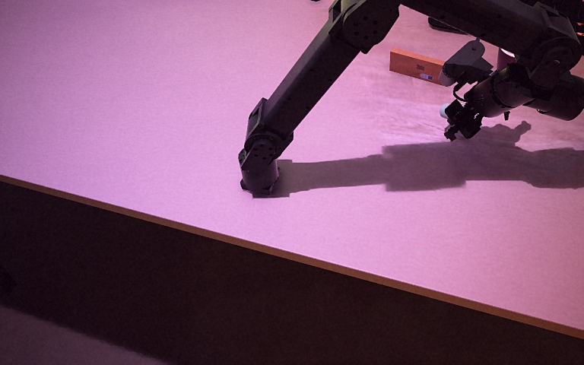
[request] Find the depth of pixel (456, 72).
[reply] Depth: 84.6 cm.
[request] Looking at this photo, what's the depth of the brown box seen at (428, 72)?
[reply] I'd estimate 111.5 cm.
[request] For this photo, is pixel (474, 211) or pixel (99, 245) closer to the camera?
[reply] Pixel (474, 211).
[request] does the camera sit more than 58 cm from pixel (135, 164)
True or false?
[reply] True
